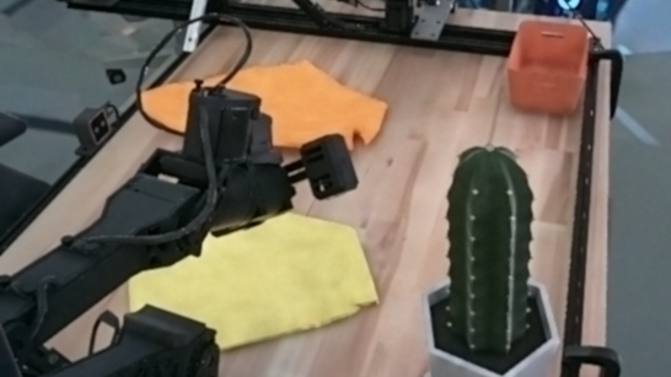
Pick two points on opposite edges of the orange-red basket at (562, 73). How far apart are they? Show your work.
Actual span ≈ 13.6 cm
Opposite edges: (507, 61), (584, 71)
Apparent span = sqrt((584 - 507)^2 + (71 - 61)^2) = 78 px
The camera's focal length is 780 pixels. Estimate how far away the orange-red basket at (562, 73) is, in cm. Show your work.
Depth = focal length * actual span / apparent span = 780 * 13.6 / 78 = 136.0 cm
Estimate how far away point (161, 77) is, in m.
1.393
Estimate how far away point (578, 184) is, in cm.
109.8
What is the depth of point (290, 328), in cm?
90.1
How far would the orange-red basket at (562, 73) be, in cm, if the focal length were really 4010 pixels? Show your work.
Depth = focal length * actual span / apparent span = 4010 * 13.6 / 78 = 699.2 cm
